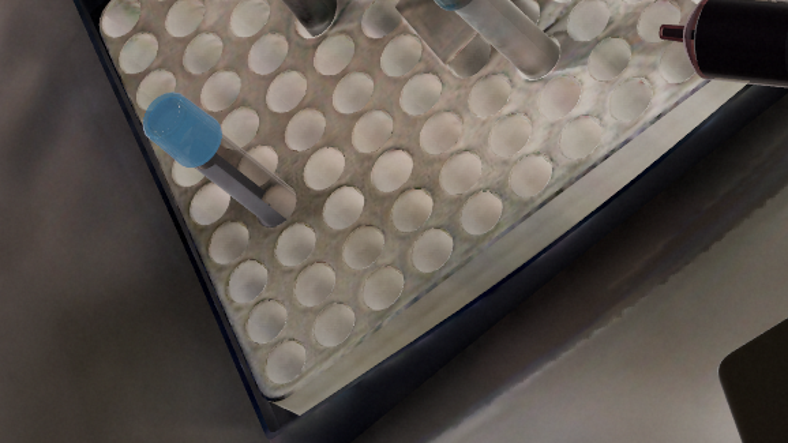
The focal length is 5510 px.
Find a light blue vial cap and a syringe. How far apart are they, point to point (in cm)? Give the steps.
Light blue vial cap: pixel (182, 135), depth ~ 140.6 cm
Syringe: pixel (731, 53), depth ~ 136.2 cm
Offset in the image plane ~ 14.1 cm
Depth offset = 140.6 - 136.2 = 4.4 cm
Straight-line distance = sqrt(offset in the image plane**2 + depth offset**2) = sqrt(14.1**2 + 4.4**2) = 14.8 cm
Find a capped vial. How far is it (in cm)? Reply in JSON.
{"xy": [526, 53], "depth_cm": 141.2}
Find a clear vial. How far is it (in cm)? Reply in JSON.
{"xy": [273, 194], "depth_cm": 143.8}
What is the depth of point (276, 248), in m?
1.44
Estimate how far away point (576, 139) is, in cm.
141.2
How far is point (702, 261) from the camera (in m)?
1.40
